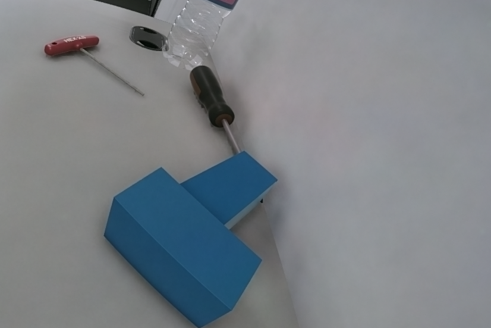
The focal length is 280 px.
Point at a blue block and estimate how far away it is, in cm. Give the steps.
Location: (171, 255)
Endpoints: (120, 192), (237, 301)
Size in the image = sqrt((237 - 120)^2 + (301 - 192)^2) = 160 px
True size ≈ 8.0 cm
Distance from the camera = focal length * true size / size in the image = 280 * 8.0 / 160 = 14.0 cm
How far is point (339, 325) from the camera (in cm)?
15.1
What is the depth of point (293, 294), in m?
0.196
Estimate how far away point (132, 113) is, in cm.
25.5
